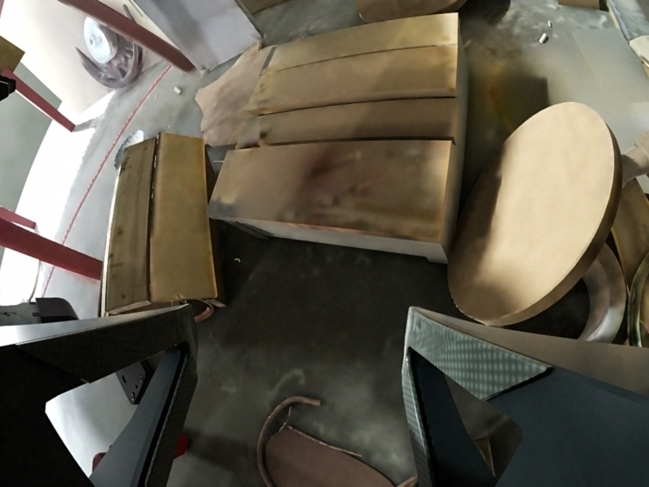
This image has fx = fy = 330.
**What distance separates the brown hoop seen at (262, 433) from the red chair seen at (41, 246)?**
Approx. 47.3 centimeters

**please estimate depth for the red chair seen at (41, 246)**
Approx. 41.8 centimeters

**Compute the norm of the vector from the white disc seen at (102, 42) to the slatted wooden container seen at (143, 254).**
Approx. 84.2 centimeters

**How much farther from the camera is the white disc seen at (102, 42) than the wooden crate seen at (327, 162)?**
Approx. 42.4 centimeters

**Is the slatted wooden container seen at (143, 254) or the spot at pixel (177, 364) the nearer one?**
The spot at pixel (177, 364)

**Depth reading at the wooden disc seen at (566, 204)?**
Approx. 13.8 centimeters

